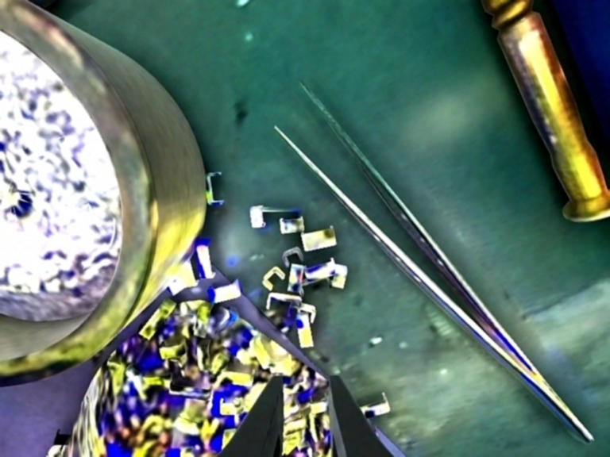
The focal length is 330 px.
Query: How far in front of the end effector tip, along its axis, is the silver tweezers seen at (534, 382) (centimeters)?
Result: 2.3 cm ahead.
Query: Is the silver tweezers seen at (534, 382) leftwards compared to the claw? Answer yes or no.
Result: No.
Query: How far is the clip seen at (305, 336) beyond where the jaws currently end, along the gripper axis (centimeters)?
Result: About 2.9 cm, forward only.
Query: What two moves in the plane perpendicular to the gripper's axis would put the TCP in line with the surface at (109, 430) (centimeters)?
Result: The in-plane displacement from the gripper axis to the surface at (109, 430) amounts to 7.1 cm to the left and 2.8 cm down.
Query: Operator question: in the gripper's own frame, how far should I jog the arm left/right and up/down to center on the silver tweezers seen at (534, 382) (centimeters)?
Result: It's 8.8 cm to the right and 1.9 cm down.
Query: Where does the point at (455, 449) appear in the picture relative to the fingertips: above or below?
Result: In the picture, the point at (455, 449) is below the fingertips.
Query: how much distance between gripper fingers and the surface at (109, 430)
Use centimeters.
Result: Close to 7.7 cm.
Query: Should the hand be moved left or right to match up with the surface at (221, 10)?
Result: Left, that's it.
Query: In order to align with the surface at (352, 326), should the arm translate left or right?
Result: Right, that's it.
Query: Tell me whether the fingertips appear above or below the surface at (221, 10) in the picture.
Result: In the picture, the fingertips are below the surface at (221, 10).
